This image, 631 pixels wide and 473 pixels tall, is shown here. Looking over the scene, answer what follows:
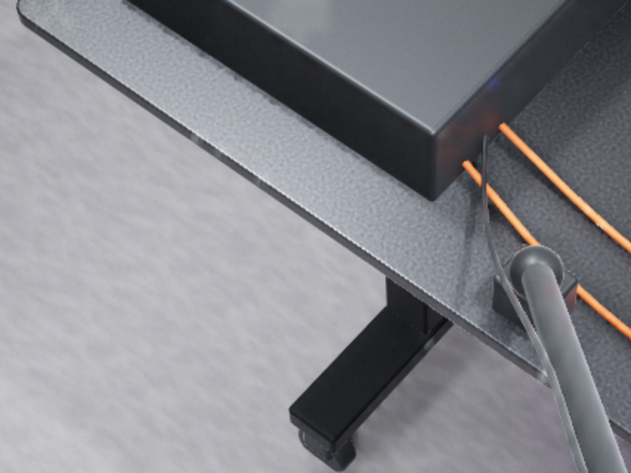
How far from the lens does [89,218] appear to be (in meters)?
2.32

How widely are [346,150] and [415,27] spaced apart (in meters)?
0.12

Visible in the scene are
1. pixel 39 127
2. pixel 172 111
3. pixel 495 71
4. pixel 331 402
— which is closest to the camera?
pixel 495 71

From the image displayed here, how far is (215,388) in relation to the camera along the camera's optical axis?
218.6 centimetres

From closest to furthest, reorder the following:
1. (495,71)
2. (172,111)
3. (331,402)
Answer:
(495,71) → (172,111) → (331,402)

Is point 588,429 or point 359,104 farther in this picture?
point 359,104

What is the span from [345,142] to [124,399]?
33.24 inches

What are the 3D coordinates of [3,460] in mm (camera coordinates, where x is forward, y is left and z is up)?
(2148, 365, -262)

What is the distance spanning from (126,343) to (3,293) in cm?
17.3

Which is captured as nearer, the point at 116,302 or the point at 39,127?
the point at 116,302

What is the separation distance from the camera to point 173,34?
4.912ft

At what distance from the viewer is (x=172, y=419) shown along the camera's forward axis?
2.17 m

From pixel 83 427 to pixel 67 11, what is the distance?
77.2 centimetres

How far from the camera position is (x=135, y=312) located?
224.5cm

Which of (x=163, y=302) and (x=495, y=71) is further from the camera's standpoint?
(x=163, y=302)

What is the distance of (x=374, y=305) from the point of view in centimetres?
223.6

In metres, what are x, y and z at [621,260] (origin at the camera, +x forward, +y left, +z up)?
(1.359, -0.227, -0.018)

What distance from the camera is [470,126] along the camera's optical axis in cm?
136.5

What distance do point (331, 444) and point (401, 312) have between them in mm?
174

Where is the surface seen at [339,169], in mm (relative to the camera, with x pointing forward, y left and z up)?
(1416, -18, 52)

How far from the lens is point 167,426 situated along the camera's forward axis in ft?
7.09

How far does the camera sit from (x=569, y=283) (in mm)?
1295

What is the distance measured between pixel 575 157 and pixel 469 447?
781 millimetres
